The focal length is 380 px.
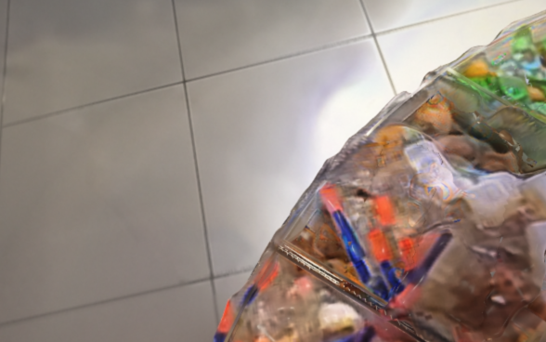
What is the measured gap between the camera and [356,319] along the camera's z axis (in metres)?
0.323

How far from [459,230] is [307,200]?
138mm

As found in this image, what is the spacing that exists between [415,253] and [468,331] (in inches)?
2.59

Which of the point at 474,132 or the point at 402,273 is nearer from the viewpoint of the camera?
the point at 402,273

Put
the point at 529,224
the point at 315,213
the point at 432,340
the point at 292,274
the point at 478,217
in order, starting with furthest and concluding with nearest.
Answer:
the point at 315,213, the point at 292,274, the point at 478,217, the point at 529,224, the point at 432,340

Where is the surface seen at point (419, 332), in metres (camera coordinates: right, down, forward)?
(0.103, 0.113, 0.270)

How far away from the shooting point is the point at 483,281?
28.6 centimetres

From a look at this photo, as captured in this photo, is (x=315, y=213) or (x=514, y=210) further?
(x=315, y=213)

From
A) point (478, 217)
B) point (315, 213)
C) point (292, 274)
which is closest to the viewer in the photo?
point (478, 217)

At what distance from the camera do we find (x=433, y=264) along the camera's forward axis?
11.09 inches

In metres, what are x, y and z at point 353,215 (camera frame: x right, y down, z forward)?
(0.074, 0.040, 0.352)

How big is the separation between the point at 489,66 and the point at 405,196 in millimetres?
199

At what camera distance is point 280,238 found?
371 millimetres

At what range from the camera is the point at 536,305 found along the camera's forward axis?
28.2 centimetres

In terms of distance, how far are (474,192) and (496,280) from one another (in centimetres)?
8.1

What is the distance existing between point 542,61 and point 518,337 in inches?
12.14

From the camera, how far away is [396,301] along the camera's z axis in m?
0.292

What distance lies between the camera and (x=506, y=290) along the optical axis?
280mm

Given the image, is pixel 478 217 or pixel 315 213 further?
pixel 315 213

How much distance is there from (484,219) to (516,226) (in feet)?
0.083

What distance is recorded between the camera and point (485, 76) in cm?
40.7

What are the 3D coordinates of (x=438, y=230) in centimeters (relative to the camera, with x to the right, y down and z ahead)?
(12.9, 4.6, 29.7)

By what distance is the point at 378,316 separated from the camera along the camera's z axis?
29.5 cm
